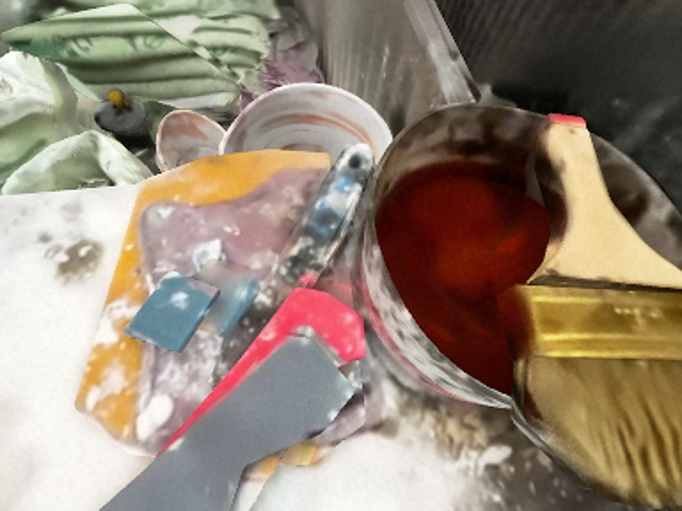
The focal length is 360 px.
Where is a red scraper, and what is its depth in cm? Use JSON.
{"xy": [345, 339], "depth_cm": 19.8}
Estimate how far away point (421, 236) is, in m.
0.23
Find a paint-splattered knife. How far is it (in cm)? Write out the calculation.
Location: (341, 185)
Opposite edges: (278, 258), (317, 281)
Size in pixels = sqrt((317 - 278)**2 + (281 - 258)**2) = 45 px
Physical size ~ 2.7 cm
Distance = focal length * physical size / size in pixels = 360 * 2.7 / 45 = 21.6 cm
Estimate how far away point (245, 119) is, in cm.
53.6
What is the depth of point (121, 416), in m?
0.18
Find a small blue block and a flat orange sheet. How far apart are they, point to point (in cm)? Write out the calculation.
Small blue block: at (178, 320), depth ~ 19.6 cm
Flat orange sheet: at (130, 387), depth ~ 18.6 cm
Gap across the image ~ 3.8 cm
Depth gap = 19.6 - 18.6 = 1.0 cm
Straight-line distance = sqrt(gap across the image**2 + depth gap**2) = sqrt(3.8**2 + 1.0**2) = 3.9 cm
